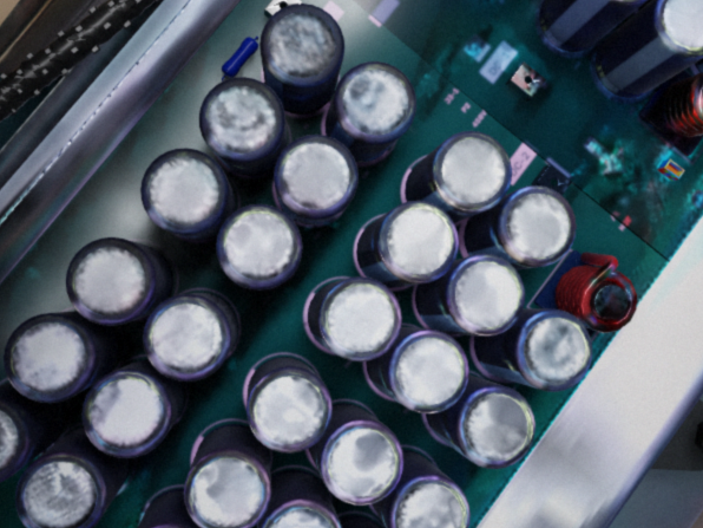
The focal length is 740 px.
Please tell me the depth of the capacitor seen at (472, 281) as seen from the camera.
[A] 170 mm
[B] 582 mm
[C] 315 mm
[D] 1077 mm
Answer: [C] 315 mm
Where along the depth axis is point (57, 504), counting from the camera?
[A] 88 mm
[B] 290 mm
[C] 160 mm
Answer: [B] 290 mm
I'd like the distance from the camera to point (480, 11).
[A] 215 mm
[B] 68 mm
[C] 382 mm
[D] 121 mm
Answer: [C] 382 mm
Farther one, point (150, 331) or point (6, 331)?
[A] point (150, 331)
[B] point (6, 331)
Answer: [B] point (6, 331)
the depth at point (202, 33)?
[A] 757 mm
[B] 360 mm
[C] 81 mm
[D] 171 mm
Answer: [B] 360 mm
How much distance separates the camera from point (40, 280)?
[A] 176 mm
[B] 349 mm
[C] 692 mm
[D] 1373 mm
Answer: [B] 349 mm
Calculate the distance from the capacitor seen at (472, 281) to point (202, 33).
[A] 178 mm
[B] 1083 mm
[C] 593 mm
[D] 325 mm
Answer: [A] 178 mm
